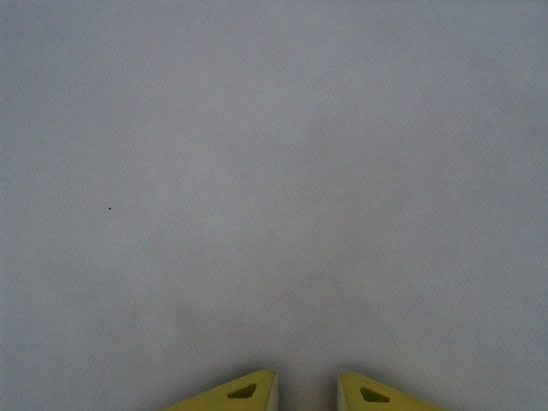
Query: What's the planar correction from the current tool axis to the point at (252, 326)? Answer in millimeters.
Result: The alignment correction needed for the point at (252, 326) in the gripper's frame is 14 millimeters left and 11 millimeters up.
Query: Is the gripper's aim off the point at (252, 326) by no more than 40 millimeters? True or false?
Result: True.
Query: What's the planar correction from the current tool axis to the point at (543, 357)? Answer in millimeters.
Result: Move the gripper 58 millimeters right and 5 millimeters up.
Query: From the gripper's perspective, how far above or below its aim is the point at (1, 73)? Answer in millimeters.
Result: About 67 millimeters up.
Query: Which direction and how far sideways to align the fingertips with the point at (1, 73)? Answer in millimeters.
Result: 90 millimeters left, roughly.
